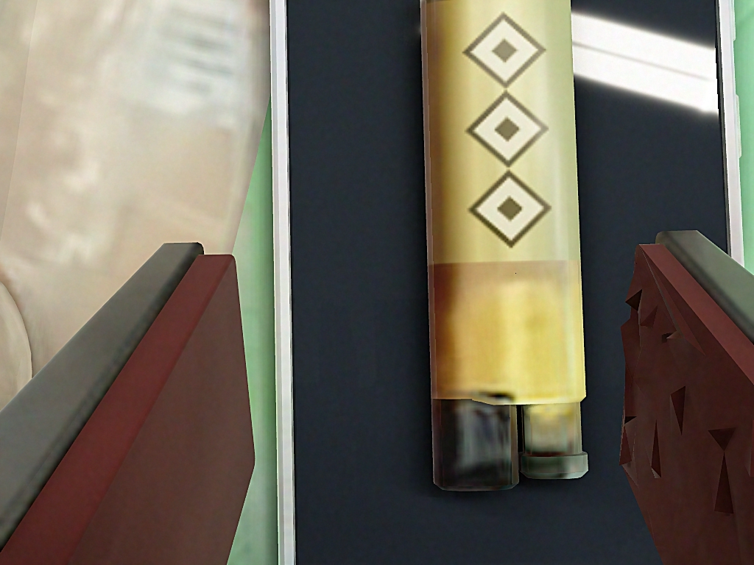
- Tell me the sideways offset of the yellow lighter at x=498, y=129 relative to the end effector. (Unit: centimeters)
= right: 1.3
- Would the tool's pointing direction hit within 2.7 cm of pixel x=255, y=323? True or false?
= false
- do i go right to grab pixel x=79, y=268? True or false?
= false
- Is the gripper going to be short of the yellow lighter even after moving 10 cm in the direction it points? True or false?
= false
- Give the two-axis move, ignoring depth, that centers the gripper on pixel x=345, y=458. (Unit: centimeters)
= left: 1.1, down: 4.4
- Estimate the vertical offset, in the gripper's own frame, from the end-effector axis to the yellow lighter. (Unit: centimeters)
= up: 0.8
